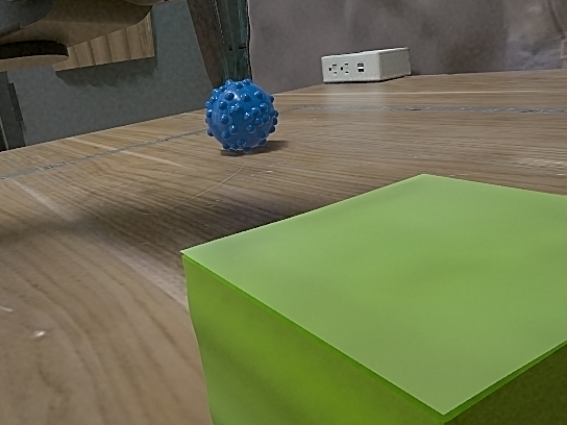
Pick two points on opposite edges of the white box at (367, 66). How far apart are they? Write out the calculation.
Physical size ≈ 15.4 cm
Endpoints: (322, 70), (410, 63)
Size in the image = √((410 - 322)² + (70 - 63)²) = 88 px
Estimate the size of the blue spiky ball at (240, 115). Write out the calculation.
Physical size ≈ 6.0 cm
Endpoints: (206, 115), (278, 115)
Size in the image = 278 - 206 = 72 px
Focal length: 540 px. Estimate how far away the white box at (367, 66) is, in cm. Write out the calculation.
Distance = focal length · physical size / size in the image = 540 · 15.4 / 88 = 94.5 cm
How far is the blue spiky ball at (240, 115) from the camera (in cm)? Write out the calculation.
Distance = focal length · physical size / size in the image = 540 · 6.0 / 72 = 45.0 cm
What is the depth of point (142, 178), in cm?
40.9
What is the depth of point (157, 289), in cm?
20.8
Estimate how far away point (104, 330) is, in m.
0.18
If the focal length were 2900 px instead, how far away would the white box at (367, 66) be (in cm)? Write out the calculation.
Distance = focal length · physical size / size in the image = 2900 · 15.4 / 88 = 507.5 cm
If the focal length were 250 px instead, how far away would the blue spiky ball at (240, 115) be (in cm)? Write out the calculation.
Distance = focal length · physical size / size in the image = 250 · 6.0 / 72 = 20.8 cm
